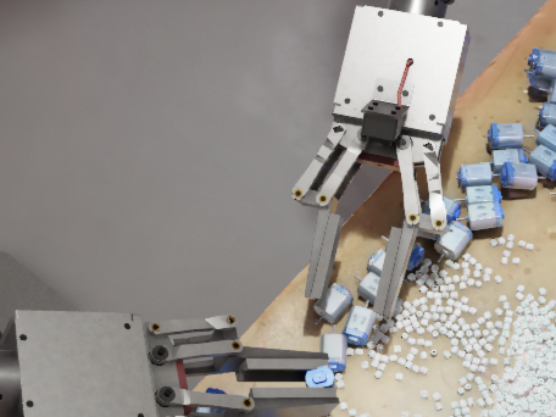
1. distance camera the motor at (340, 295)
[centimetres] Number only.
86.4
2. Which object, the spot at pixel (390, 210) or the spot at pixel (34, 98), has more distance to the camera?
spot at pixel (34, 98)
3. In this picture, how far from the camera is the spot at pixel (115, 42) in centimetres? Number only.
200.5
